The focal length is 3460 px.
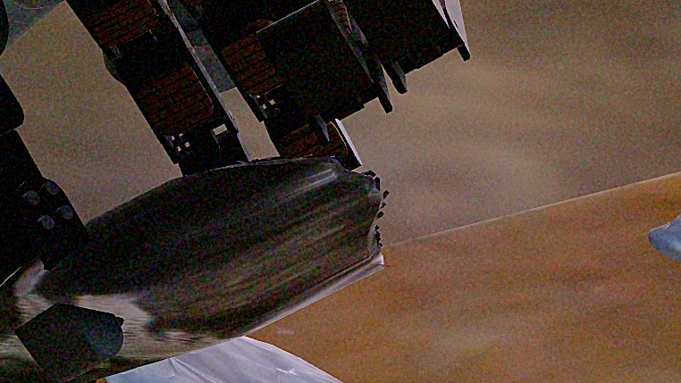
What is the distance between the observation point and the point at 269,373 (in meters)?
1.16

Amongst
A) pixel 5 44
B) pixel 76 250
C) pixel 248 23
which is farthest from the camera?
pixel 5 44

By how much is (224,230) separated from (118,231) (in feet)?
0.10

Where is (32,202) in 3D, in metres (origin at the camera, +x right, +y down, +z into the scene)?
(-0.075, 0.003, 0.846)

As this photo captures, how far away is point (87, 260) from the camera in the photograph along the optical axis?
0.85 metres

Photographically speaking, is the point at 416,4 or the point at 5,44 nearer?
the point at 416,4

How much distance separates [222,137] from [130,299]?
172 mm

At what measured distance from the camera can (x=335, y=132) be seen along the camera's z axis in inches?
39.70

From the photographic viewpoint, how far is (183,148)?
3.324 ft

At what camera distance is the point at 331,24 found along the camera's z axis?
2.841 feet

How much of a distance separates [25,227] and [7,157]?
0.02m

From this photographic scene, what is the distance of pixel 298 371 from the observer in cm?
115.4

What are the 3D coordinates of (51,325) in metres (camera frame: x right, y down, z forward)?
(-0.071, 0.033, 0.855)

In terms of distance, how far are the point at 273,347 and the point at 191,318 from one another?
315mm

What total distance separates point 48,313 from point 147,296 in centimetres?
2.5

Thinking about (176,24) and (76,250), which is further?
(176,24)

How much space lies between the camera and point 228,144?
1015mm

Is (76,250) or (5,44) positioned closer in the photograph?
(76,250)

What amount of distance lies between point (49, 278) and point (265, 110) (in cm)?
18.0

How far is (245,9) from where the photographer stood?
38.68 inches

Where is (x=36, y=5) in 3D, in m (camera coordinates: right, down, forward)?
(-0.080, -0.049, 0.909)

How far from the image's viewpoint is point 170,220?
86.5 centimetres

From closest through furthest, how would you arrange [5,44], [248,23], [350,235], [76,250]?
[76,250] < [350,235] < [248,23] < [5,44]
